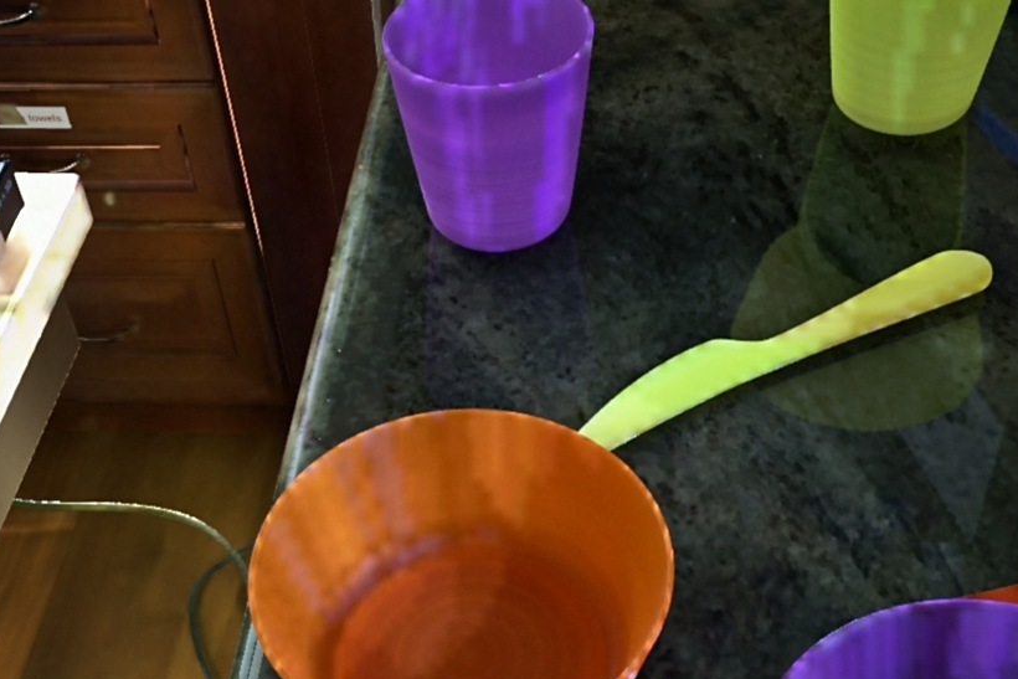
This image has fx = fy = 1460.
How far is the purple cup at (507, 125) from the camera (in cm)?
53.8
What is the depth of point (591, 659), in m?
0.435
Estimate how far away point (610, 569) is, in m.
0.443
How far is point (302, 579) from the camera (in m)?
0.437
